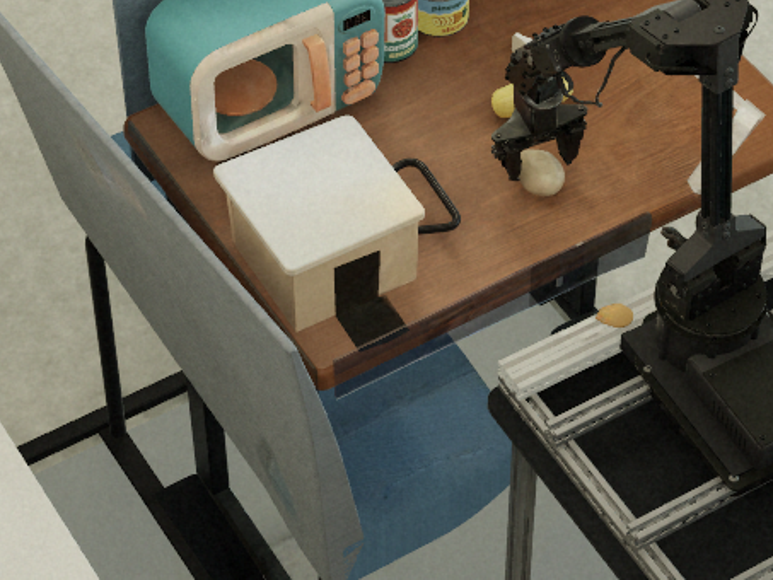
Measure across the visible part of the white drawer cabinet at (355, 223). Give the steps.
True size ≈ 17.4 cm
Edges: (254, 271), (414, 196)
Apparent size = sqrt((414 - 254)^2 + (271 - 196)^2) = 177 px
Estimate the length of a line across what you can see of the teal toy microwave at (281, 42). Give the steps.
True size ≈ 24.6 cm
Edges: (153, 96), (382, 1)
Apparent size = sqrt((382 - 153)^2 + (96 - 1)^2) = 248 px
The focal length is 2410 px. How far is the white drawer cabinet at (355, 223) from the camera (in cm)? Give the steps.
Depth = focal length * true size / apparent size = 2410 * 17.4 / 177 = 236.9 cm
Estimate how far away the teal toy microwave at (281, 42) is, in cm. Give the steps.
Depth = focal length * true size / apparent size = 2410 * 24.6 / 248 = 239.1 cm
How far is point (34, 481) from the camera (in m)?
2.062
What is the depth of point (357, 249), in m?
2.227
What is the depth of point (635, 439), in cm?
222.2
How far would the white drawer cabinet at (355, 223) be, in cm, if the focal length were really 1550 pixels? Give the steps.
Depth = focal length * true size / apparent size = 1550 * 17.4 / 177 = 152.4 cm
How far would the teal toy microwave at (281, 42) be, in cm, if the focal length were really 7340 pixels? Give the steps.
Depth = focal length * true size / apparent size = 7340 * 24.6 / 248 = 728.1 cm
